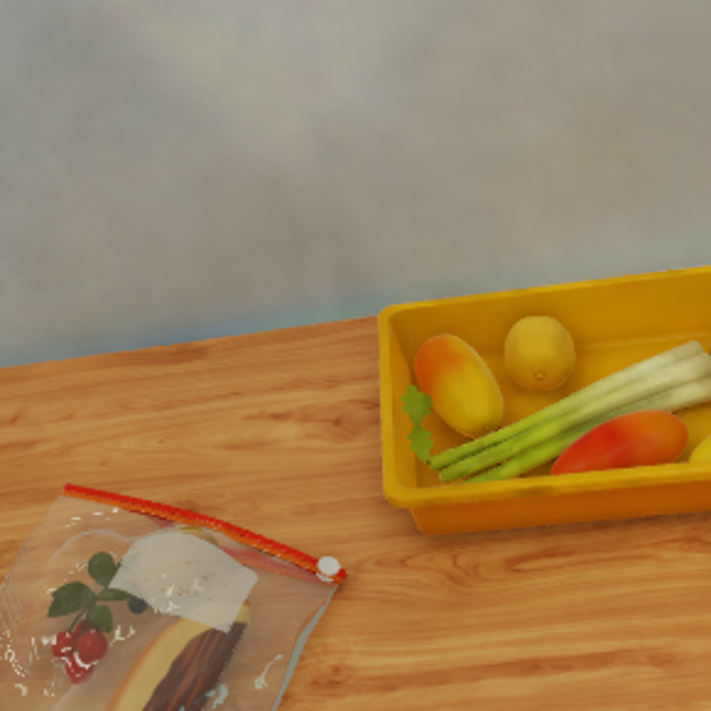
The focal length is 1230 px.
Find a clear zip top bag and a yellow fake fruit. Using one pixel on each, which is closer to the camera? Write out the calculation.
Clear zip top bag: pixel (167, 675), depth ~ 86.7 cm
Yellow fake fruit: pixel (525, 346), depth ~ 108.1 cm
Depths: 86.7 < 108.1
Answer: clear zip top bag
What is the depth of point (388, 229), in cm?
124.2
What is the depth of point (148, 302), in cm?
130.1
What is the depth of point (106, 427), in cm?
119.7
